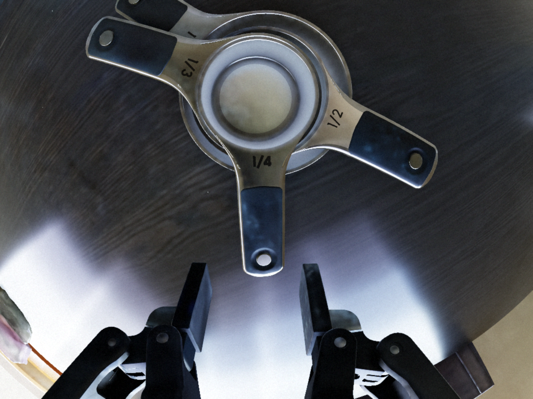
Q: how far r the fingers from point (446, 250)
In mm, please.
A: roughly 214 mm
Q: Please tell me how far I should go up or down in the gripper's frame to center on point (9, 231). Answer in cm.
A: The gripper should go 5 cm down.
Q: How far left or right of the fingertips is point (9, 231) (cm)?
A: 39 cm left or so.
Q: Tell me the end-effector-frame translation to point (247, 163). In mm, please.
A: The gripper should go 4 mm left, 48 mm up and 27 mm forward.
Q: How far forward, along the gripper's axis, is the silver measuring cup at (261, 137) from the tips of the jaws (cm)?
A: 5 cm in the pointing direction.
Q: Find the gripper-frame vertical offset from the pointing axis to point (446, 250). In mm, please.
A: The gripper should go 51 mm down.
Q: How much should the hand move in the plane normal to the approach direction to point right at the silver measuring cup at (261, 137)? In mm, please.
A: Go 3 mm right and 56 mm up.
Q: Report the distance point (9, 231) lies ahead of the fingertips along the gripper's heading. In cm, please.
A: 7 cm more.
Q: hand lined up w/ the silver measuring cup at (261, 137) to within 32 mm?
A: no
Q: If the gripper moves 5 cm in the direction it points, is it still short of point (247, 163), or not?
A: no
